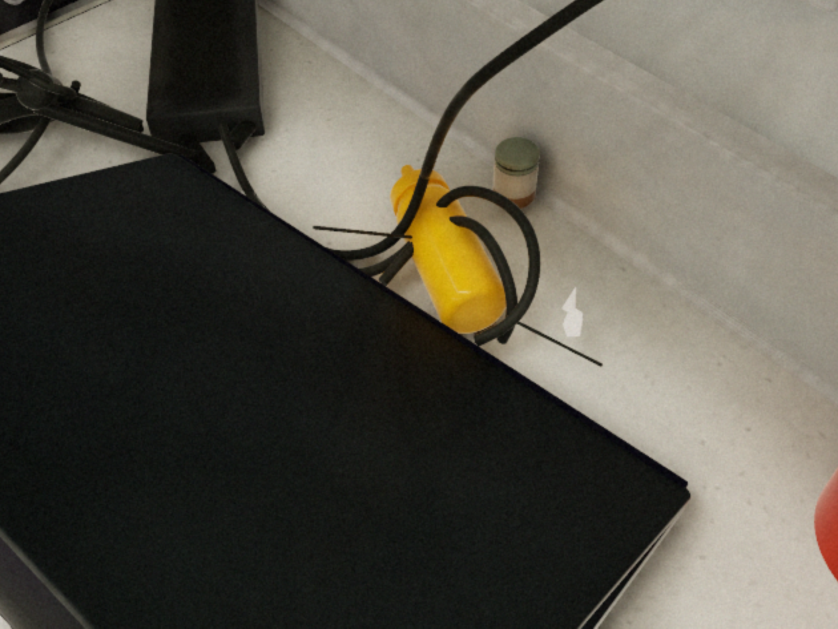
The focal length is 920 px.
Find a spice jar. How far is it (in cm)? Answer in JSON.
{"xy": [524, 161], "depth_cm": 51.9}
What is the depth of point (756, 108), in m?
0.426
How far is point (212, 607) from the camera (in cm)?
30.2
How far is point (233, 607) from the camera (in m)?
0.304
